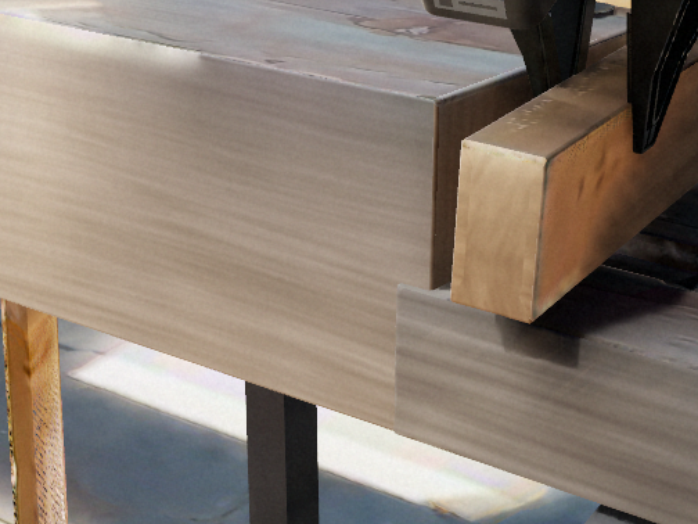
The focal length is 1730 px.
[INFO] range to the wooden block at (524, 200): 55.8 cm
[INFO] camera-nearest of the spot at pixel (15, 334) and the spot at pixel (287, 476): The spot at pixel (15, 334)
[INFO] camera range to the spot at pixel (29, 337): 114.1 cm
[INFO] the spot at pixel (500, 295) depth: 57.5 cm
